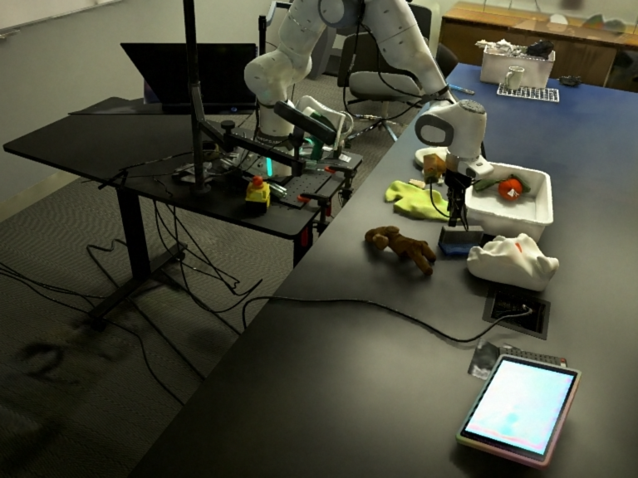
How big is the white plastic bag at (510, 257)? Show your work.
Actual span ≈ 23.7 cm
Opposite edges: (470, 249), (558, 268)
Span in pixels = sqrt((558 - 470)^2 + (268 - 249)^2) = 90 px
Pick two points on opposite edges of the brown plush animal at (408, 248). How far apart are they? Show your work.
Actual span ≈ 20.5 cm
Opposite edges: (372, 229), (433, 262)
Span in pixels = sqrt((433 - 372)^2 + (262 - 229)^2) = 69 px
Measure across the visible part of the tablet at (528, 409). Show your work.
Actual span ≈ 17.7 cm
Opposite edges: (479, 391), (564, 423)
Span in pixels = sqrt((564 - 479)^2 + (423 - 391)^2) = 91 px
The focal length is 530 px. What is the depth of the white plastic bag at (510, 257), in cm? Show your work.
Distance = focal length * actual span / span in pixels = 530 * 23.7 / 90 = 139.6 cm
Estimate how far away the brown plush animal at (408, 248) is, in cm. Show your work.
Distance = focal length * actual span / span in pixels = 530 * 20.5 / 69 = 157.5 cm
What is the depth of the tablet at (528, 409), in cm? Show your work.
Distance = focal length * actual span / span in pixels = 530 * 17.7 / 91 = 103.1 cm
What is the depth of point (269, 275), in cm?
264.6
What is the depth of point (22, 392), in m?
2.012
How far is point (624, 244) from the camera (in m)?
1.725
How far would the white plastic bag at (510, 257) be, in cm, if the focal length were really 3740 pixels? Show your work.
Distance = focal length * actual span / span in pixels = 3740 * 23.7 / 90 = 984.9 cm
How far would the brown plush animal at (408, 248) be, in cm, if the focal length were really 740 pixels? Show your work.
Distance = focal length * actual span / span in pixels = 740 * 20.5 / 69 = 219.9 cm
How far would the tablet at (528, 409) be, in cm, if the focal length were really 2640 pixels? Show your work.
Distance = focal length * actual span / span in pixels = 2640 * 17.7 / 91 = 513.5 cm
